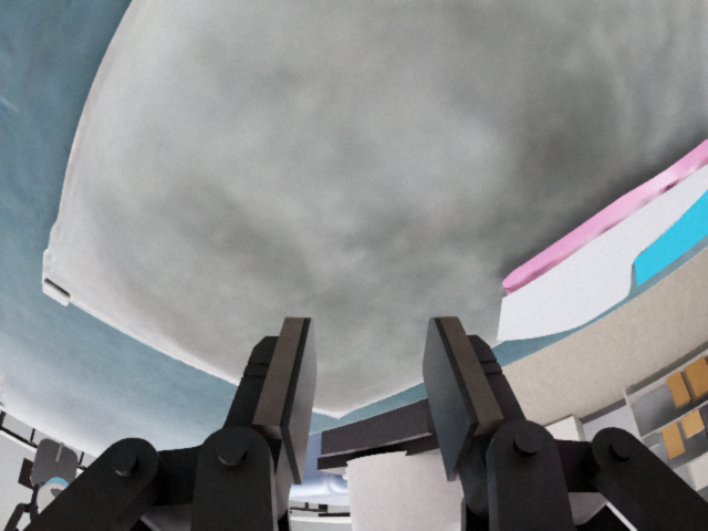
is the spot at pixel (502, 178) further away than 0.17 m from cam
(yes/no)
No.
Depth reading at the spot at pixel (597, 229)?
0.080 m.
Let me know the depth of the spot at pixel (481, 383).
0.063 m.
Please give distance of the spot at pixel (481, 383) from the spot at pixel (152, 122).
0.091 m.
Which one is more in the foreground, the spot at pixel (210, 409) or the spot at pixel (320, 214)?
The spot at pixel (320, 214).
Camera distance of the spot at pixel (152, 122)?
0.065 m.
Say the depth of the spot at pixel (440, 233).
0.089 m.
